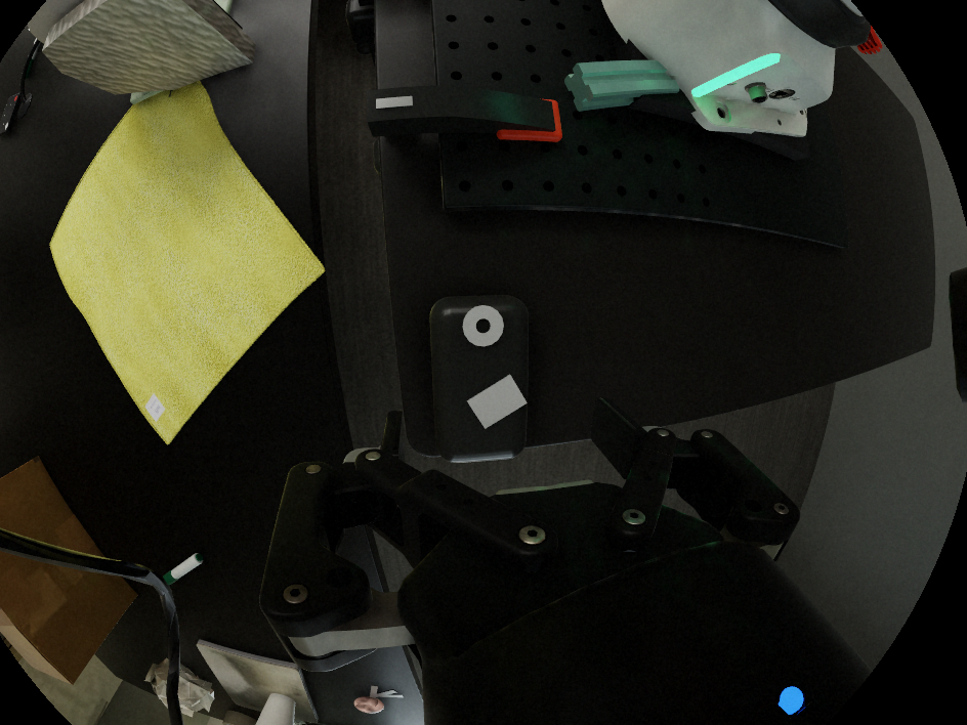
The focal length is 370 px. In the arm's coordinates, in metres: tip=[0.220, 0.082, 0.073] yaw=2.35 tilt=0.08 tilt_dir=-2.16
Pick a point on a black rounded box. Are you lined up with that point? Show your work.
Black rounded box: at (471, 394)
Where the gripper would land: (488, 393)
Error right in the image ≈ -0.008 m
Error up in the image ≈ 0.000 m
Image right, in the arm's axes = (cos(yaw), sin(yaw)) = (cos(2.35), sin(2.35)) = (-0.703, 0.711)
Image up, in the arm's axes = (-sin(yaw), cos(yaw)) = (-0.711, -0.703)
Move = error right · image right + error up · image up = -0.008 · (-0.703, 0.711) + 0.000 · (-0.711, -0.703) = (0.006, -0.006) m
Goal = tip + move = (0.220, 0.082) + (0.006, -0.006) = (0.226, 0.076) m
Distance to move = √(0.006² + (-0.006)²) = 0.008 m
Lined up (within 0.02 m)? 0.008 < 0.02, so yes
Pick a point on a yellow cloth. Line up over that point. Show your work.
Yellow cloth: at (190, 253)
Where the gripper would land: (488, 393)
Error right in the image ≈ -0.290 m
Error up in the image ≈ 0.106 m
Image right, in the arm's axes = (cos(yaw), sin(yaw)) = (cos(2.35), sin(2.35)) = (-0.703, 0.711)
Image up, in the arm's axes = (-sin(yaw), cos(yaw)) = (-0.711, -0.703)
Move = error right · image right + error up · image up = -0.290 · (-0.703, 0.711) + 0.106 · (-0.711, -0.703) = (0.129, -0.281) m
Goal = tip + move = (0.220, 0.082) + (0.129, -0.281) = (0.349, -0.199) m
Distance to move = √(0.129² + (-0.281)²) = 0.309 m
Already lined up (within 0.02 m)? 0.309 ≥ 0.02, so no
